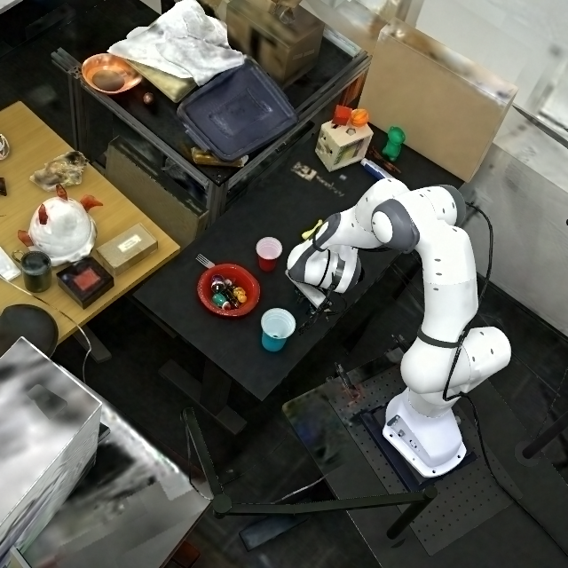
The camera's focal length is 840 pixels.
Looking through the camera, the red cup at <268, 251> is about 2.55 meters away.
The camera sees the black box at <85, 287> at a depth of 2.35 meters.
Of the white dome at <55, 234> and the wooden toy box at <346, 151>, the one nearer the lens is the white dome.
In camera coordinates, point <248, 276> has a depth of 2.48 meters.
The dark blue bin lid at <240, 99> lies at roughly 2.69 meters from the camera.
The real-world distance between the black box at <85, 287> and the dark blue bin lid at <240, 99> is approximately 0.81 meters.
